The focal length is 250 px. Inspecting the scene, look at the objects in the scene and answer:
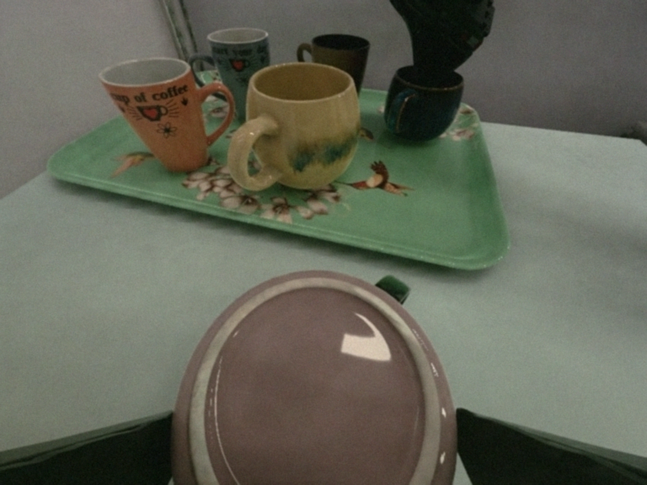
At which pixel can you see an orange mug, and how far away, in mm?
(168, 103), 206 mm

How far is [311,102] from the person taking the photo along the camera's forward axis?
0.576 feet

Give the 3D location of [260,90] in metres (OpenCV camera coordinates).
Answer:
(-0.057, -0.139, 0.225)

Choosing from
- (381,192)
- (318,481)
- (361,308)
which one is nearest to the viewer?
(318,481)

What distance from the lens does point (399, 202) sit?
243mm

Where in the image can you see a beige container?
[318, 114]

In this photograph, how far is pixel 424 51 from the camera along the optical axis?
283mm

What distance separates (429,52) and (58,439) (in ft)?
1.269

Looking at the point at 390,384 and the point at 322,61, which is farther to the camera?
the point at 322,61

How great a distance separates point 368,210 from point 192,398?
19.8 centimetres

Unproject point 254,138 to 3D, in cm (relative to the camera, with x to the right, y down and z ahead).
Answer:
(-4.8, -7.2, 17.2)

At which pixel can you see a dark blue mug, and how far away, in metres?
[419, 123], 0.282 metres

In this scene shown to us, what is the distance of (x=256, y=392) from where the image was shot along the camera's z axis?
0.237 feet

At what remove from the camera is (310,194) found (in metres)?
0.248

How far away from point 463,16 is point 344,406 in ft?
1.051

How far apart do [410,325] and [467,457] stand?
3.9 cm

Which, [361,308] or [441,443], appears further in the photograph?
[361,308]

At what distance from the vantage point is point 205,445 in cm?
6.3

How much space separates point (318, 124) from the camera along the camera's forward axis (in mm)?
184

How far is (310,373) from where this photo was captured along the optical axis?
0.249ft
